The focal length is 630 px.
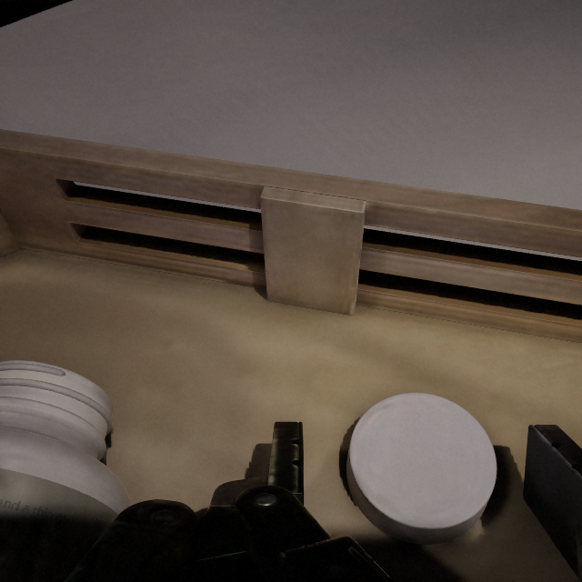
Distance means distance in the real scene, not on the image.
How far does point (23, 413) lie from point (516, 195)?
20.0 centimetres

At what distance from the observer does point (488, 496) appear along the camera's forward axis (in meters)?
0.16

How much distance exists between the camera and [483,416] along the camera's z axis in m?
0.19

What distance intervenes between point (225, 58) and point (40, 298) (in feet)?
0.55

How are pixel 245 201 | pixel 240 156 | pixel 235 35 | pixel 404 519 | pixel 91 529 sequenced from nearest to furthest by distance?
pixel 91 529 → pixel 404 519 → pixel 245 201 → pixel 240 156 → pixel 235 35

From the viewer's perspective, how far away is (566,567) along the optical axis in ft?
0.53

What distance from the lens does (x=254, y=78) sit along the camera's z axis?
0.31 metres

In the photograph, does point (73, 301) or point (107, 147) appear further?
point (73, 301)

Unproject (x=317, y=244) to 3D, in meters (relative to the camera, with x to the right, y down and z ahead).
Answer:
(0.008, -0.014, 0.189)

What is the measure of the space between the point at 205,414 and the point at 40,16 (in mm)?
275

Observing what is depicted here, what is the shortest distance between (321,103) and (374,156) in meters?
0.04

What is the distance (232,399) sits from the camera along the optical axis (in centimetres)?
19.3

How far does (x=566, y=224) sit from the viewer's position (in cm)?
17.1

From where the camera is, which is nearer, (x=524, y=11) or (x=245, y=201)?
(x=245, y=201)

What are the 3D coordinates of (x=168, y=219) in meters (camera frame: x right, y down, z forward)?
(-0.040, -0.023, 0.203)

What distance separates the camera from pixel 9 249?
232mm

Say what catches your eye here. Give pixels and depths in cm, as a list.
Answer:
- white lid [429, 468]: 16.7 cm

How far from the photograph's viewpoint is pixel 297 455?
0.14 metres
